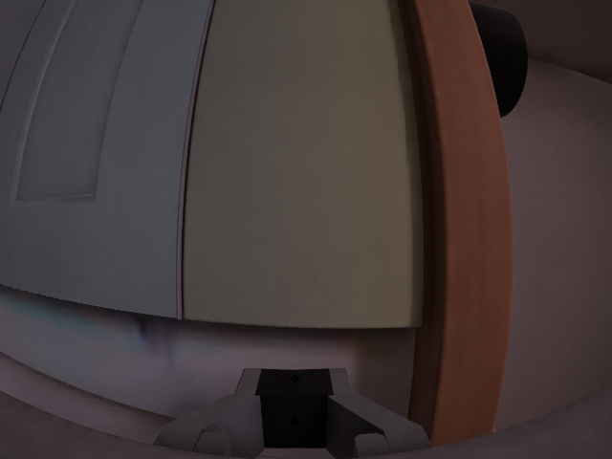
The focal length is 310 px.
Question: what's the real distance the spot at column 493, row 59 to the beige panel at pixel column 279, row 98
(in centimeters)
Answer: roughly 14.5 cm

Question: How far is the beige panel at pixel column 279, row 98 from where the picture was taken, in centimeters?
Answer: 12.0 cm.

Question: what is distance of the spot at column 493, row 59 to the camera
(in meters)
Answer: It's roughly 0.151 m from the lens.

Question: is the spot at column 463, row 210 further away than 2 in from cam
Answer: Yes.

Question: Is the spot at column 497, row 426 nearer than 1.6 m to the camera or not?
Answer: Yes.

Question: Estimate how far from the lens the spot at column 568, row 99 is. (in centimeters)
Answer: Close to 73.5 cm.

